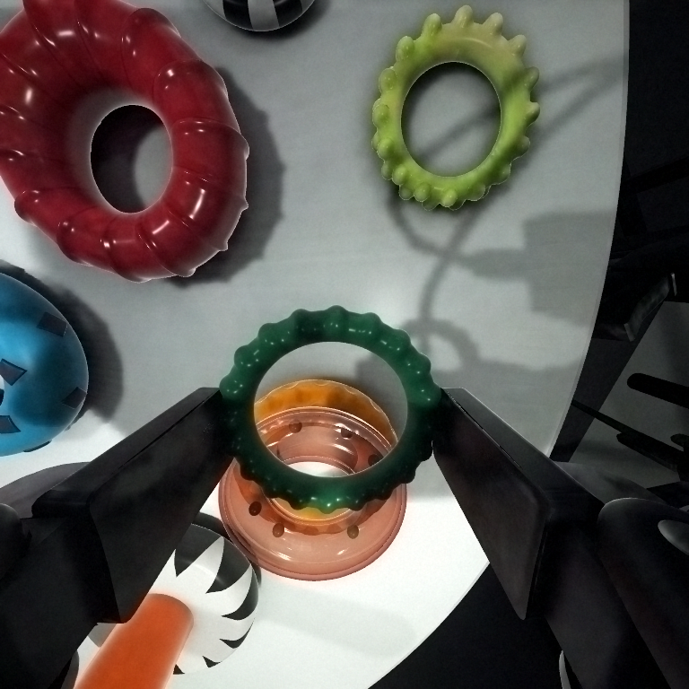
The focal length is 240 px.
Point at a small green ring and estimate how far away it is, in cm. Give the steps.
Pixel: (304, 333)
Opposite edges: (219, 422), (441, 397)
Span in the image = √((441 − 219)² + (422 − 397)²) = 223 px
Real span ≈ 5.6 cm
Distance from the camera = focal length × real span / span in the image = 240 × 5.6 / 223 = 6.0 cm
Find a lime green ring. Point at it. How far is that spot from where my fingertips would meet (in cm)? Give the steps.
Where the fingertips would meet: at (332, 412), depth ≈ 7.2 cm
Lime green ring: at (517, 111), depth ≈ 9.5 cm
Ahead = object depth − fingertip depth = 9.5 − 7.2 = 2.3 cm
Right of the fingertips ≈ 7.3 cm
Down from the fingertips ≈ -11.3 cm
Straight-line distance = √(ahead² + right² + down²) = √(2.3² + 7.3² + (-11.3)²) = 13.6 cm
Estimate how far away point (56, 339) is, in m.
0.110
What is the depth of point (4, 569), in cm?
2.3
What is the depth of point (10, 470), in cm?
14.5
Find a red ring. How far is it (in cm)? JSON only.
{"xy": [82, 51], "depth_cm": 8.0}
